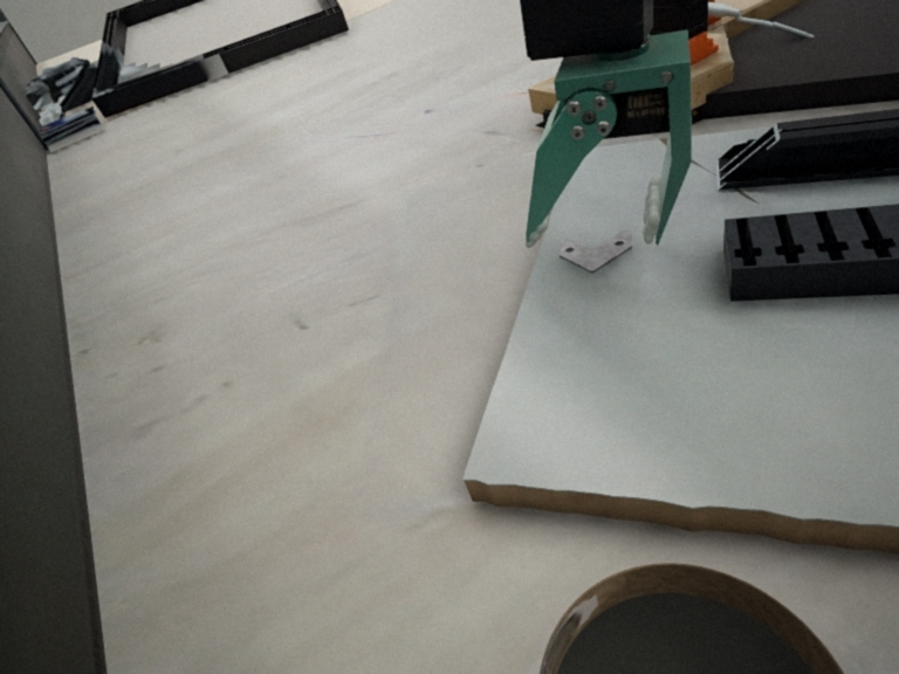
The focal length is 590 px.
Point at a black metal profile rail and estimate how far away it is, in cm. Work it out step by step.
Pixel: (793, 143)
Endpoints: (805, 119), (810, 182)
Span in pixels = √((810 - 805)² + (182 - 119)²) = 63 px
Actual span ≈ 3.0 cm
Distance from the camera = focal length × actual span / span in pixels = 590 × 3.0 / 63 = 28.1 cm
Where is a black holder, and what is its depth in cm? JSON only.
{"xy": [872, 256], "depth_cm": 22.0}
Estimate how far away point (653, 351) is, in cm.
23.6
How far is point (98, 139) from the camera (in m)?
0.853
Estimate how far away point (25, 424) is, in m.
0.266
